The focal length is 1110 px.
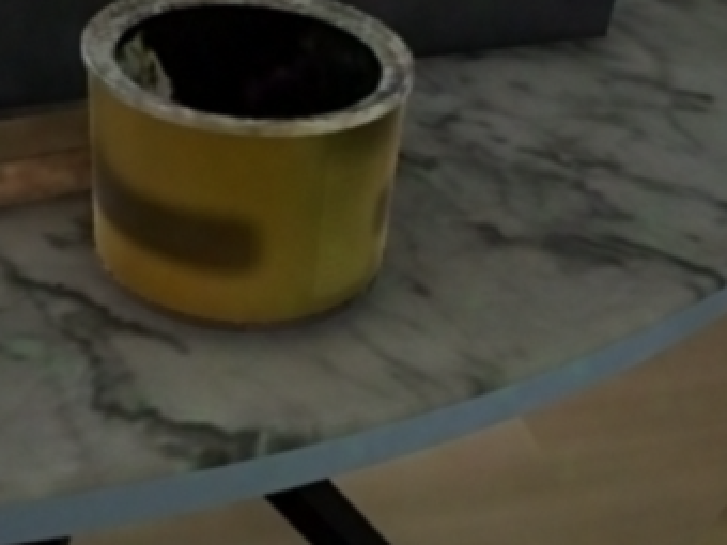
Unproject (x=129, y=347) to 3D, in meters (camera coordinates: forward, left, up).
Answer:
(0.281, 0.060, -0.019)

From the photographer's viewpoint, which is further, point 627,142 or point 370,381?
point 627,142

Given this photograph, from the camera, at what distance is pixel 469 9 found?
1.443ft

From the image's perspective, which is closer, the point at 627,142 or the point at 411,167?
the point at 411,167

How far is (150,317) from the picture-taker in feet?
0.96

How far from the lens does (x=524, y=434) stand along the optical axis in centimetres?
137.5

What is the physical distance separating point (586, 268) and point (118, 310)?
139 mm

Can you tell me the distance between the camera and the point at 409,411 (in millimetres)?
276

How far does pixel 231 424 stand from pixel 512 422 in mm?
1161

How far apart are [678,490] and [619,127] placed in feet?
3.30

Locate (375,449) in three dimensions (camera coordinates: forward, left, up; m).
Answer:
(0.278, -0.003, -0.045)

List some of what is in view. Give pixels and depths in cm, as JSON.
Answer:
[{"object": "yellow can", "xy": [274, 210], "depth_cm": 27.0}]

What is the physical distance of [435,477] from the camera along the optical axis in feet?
4.25

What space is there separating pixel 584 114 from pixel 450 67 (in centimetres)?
5.7

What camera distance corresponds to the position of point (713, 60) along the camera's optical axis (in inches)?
18.73

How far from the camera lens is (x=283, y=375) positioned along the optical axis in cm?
27.9

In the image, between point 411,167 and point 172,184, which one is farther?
point 411,167

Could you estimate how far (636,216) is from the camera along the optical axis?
0.36 meters
